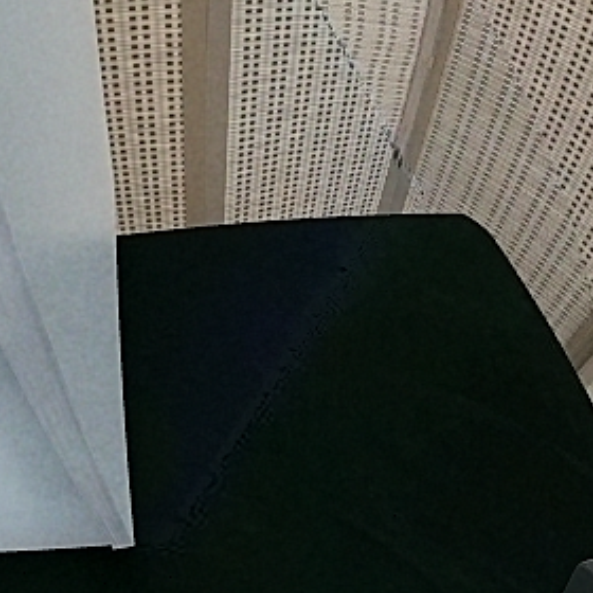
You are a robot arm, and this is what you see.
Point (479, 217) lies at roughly 923 millimeters from the camera.
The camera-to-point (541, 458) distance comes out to 458 millimeters.
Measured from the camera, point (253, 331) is 509 millimeters away.
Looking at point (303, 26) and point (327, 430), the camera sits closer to point (327, 430).
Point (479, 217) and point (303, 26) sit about 458 millimeters from each other.
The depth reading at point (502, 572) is 377 millimeters.
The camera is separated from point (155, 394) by 445 millimeters.
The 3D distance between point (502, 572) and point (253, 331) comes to 324 millimeters.
